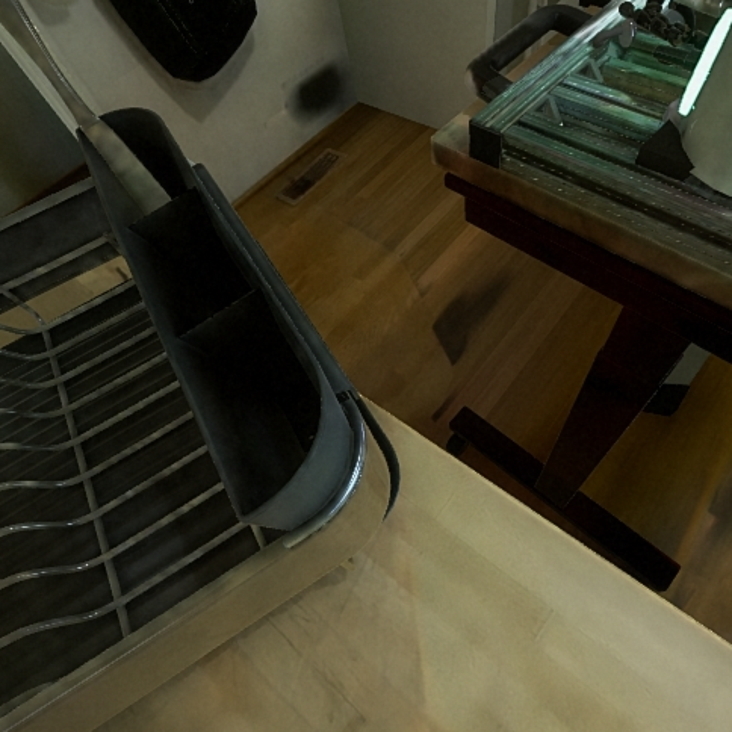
Between the dish rack at <61, 707> and the dark grey utensil holder at <268, 359>, the object deeper in the scene is the dark grey utensil holder.
Seen from the camera, the surface at <289, 528> lies at a depth of 18.0 cm.
The camera is separated from the surface at <660, 339> by 45.8 cm.
With the surface at <324, 421> set to zero depth, the surface at <676, 179> sits at 20.3 cm.
From where the picture was taken, the surface at <558, 439> is about 77.2 cm away.
Measured from the camera, the surface at <155, 0> is 149.4 cm away.
The surface at <351, 452> sits 20.2 cm from the camera.
